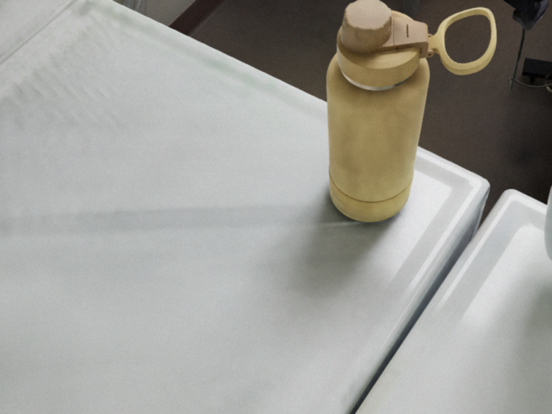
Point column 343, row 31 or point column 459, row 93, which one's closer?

Point column 343, row 31

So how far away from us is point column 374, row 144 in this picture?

529 mm

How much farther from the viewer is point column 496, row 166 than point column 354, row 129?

1463 mm

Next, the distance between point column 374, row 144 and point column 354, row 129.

25 mm

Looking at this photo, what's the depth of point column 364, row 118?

499 mm

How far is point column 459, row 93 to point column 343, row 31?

1836 mm

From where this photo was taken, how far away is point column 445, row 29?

481 mm

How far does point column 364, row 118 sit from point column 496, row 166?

1633 mm

